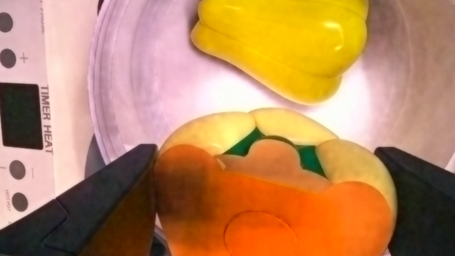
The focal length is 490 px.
Prompt: Lining up with the yellow vegetable at <309, 18> — what's the left/right and up/down move for the gripper? (Unit: mm)
Response: 21 mm to the right / 21 mm up.

Prompt: How deep is the yellow vegetable at <309, 18> relative to the fingertips, in the gripper's pointing direction? (Unit: mm)
Response: Around 61 mm.

